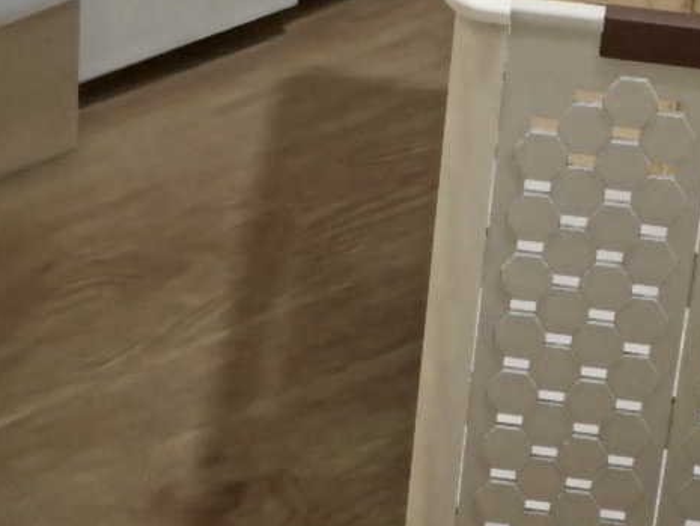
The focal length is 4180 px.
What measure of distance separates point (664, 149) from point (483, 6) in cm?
12.8

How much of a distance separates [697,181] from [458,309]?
159 millimetres

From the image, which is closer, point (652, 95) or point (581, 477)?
point (652, 95)

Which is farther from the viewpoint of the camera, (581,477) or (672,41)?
(581,477)

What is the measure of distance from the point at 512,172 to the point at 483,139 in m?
0.026

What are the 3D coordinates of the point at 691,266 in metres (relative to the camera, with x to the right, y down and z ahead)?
(0.179, 0.002, 2.195)

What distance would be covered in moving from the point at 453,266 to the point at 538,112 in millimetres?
118

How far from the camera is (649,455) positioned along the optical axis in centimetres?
228.9

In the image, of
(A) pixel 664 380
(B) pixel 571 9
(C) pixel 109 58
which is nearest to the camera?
(B) pixel 571 9

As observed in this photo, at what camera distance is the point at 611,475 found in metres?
2.301

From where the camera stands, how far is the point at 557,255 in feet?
7.217

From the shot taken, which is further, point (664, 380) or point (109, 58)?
point (109, 58)

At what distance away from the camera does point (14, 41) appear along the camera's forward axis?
268.2 cm

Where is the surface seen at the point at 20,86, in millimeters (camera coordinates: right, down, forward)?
(-214, -114, 2710)

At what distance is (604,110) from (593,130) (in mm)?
14

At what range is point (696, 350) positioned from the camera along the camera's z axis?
87.94 inches

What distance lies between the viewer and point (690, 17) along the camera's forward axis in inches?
82.44

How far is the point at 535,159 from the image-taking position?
7.077 ft

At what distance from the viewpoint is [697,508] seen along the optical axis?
2310mm

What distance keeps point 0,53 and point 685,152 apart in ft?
2.206

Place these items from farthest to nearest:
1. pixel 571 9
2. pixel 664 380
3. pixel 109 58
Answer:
pixel 109 58
pixel 664 380
pixel 571 9

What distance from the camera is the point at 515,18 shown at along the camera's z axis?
209.8cm

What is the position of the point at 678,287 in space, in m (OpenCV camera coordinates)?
(0.173, 0.013, 2.205)
